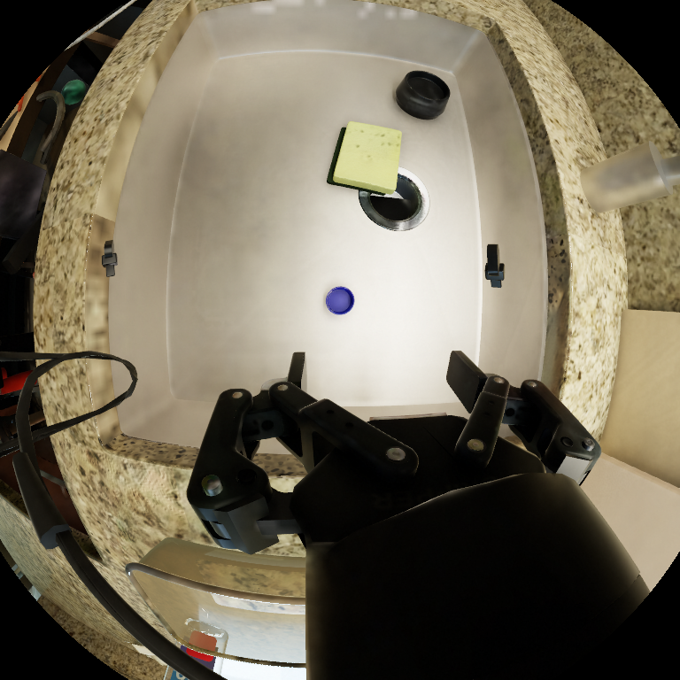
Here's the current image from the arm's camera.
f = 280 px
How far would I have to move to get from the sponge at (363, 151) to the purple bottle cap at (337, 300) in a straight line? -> Around 17.5 cm, point to point.
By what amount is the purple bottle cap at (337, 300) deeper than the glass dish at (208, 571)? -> About 16.0 cm further away.
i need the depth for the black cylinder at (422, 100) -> I'd say 24.1 cm.
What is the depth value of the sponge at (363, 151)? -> 25.9 cm or so.
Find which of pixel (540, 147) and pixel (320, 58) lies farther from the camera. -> pixel (320, 58)
